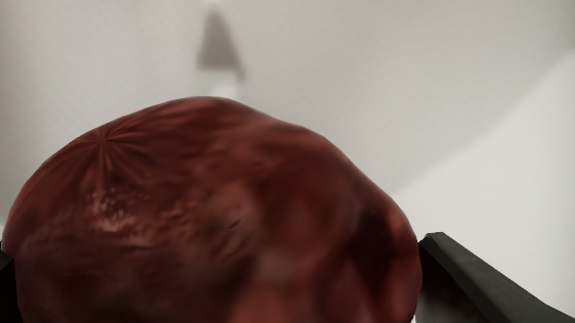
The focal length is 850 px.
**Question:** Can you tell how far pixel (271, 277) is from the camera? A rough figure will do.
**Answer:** 12cm

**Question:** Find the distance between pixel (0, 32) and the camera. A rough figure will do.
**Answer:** 17cm

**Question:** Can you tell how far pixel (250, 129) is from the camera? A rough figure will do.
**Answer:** 13cm

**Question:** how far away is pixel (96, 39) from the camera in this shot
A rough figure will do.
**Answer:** 18cm

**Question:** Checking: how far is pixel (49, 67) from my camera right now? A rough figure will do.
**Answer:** 18cm

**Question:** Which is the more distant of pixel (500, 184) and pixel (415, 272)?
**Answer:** Pixel (500, 184)

